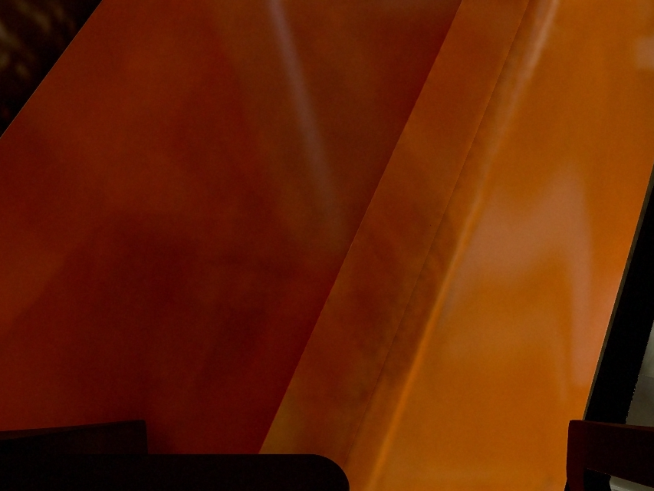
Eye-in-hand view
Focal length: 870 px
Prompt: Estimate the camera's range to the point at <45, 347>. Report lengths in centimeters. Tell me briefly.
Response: Somewhere near 24.0cm.

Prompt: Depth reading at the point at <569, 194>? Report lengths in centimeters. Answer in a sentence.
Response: The depth is 35.4cm.

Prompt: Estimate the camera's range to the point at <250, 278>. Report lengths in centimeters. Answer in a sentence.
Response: It's roughly 23.0cm from the lens.

